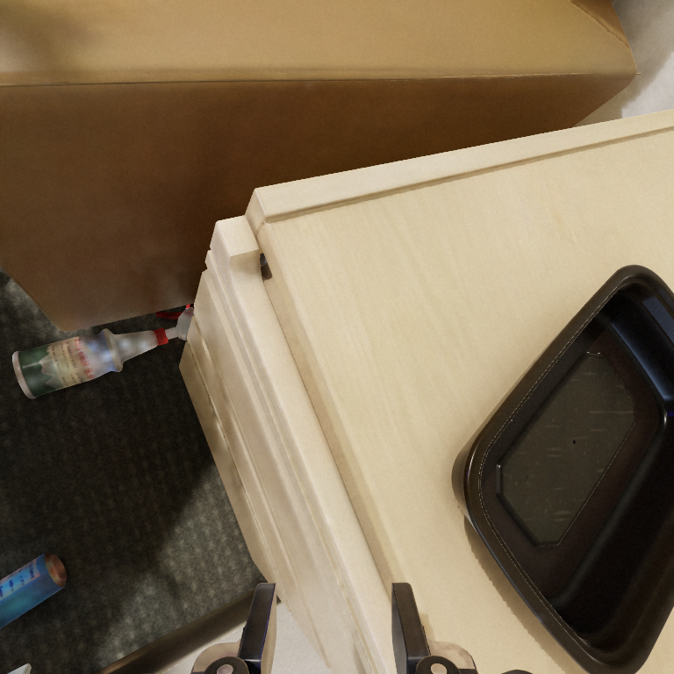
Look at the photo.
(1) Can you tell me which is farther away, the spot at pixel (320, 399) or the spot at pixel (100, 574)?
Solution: spot at pixel (100, 574)
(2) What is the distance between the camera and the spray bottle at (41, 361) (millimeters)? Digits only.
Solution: 738
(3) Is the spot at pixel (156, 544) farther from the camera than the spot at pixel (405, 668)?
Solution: yes
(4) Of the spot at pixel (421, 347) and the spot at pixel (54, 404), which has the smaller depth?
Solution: spot at pixel (421, 347)
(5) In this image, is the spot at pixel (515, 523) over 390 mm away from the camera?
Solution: no
